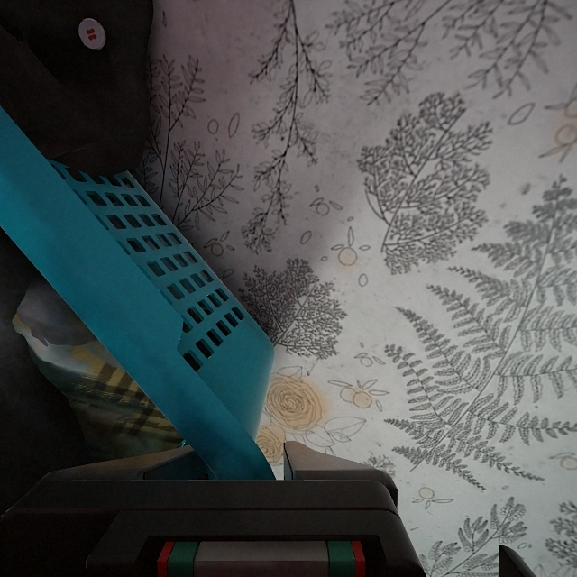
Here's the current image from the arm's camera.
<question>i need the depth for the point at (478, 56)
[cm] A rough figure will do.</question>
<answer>Estimated at 14 centimetres.</answer>
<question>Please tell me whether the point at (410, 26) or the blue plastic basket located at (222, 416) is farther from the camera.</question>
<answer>The point at (410, 26), by depth.</answer>
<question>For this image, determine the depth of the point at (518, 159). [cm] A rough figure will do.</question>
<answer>It's roughly 15 centimetres from the lens.</answer>
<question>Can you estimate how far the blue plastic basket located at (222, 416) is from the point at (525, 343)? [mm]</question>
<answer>It comes to 139 millimetres.</answer>
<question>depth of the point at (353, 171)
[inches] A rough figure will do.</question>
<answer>The camera is 7 inches from the point at (353, 171).</answer>
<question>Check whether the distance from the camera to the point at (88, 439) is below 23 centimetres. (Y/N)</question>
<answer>Y</answer>
